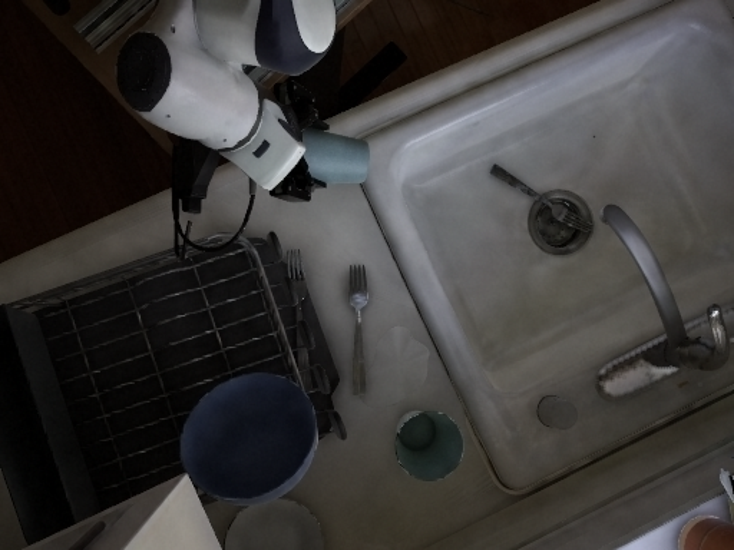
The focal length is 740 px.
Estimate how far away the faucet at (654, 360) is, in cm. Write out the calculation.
Physical size ~ 6.0 cm
Edge pixels: (646, 342), (664, 380)
Size in the image = sqrt((664 - 646)**2 + (380 - 342)**2) = 42 px
Distance from the camera = focal length * physical size / size in the image = 740 * 6.0 / 42 = 105.7 cm
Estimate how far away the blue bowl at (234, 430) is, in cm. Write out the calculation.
Physical size ~ 17.2 cm
Edge pixels: (180, 438), (316, 438)
Size in the image = 316 - 180 = 136 px
Distance from the camera = focal length * physical size / size in the image = 740 * 17.2 / 136 = 93.6 cm
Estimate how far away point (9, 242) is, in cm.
192.5
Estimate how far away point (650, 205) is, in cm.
129.8
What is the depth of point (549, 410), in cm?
102.0
